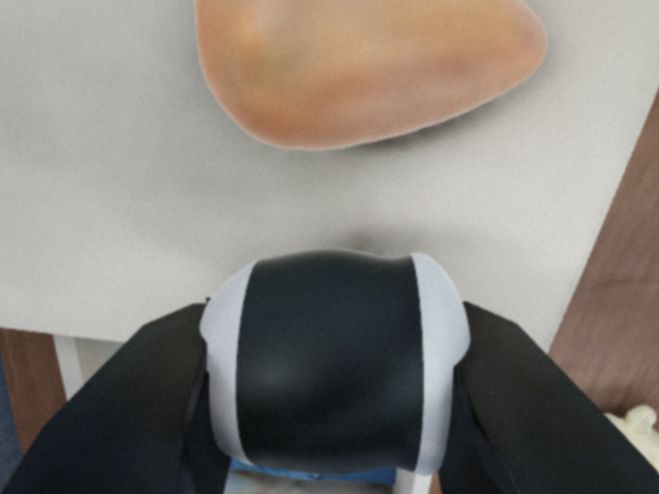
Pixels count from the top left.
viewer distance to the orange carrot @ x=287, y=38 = 47 mm
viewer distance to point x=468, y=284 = 97 mm
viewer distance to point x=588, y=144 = 82 mm
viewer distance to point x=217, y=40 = 50 mm
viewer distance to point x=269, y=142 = 62 mm
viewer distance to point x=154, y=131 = 87 mm
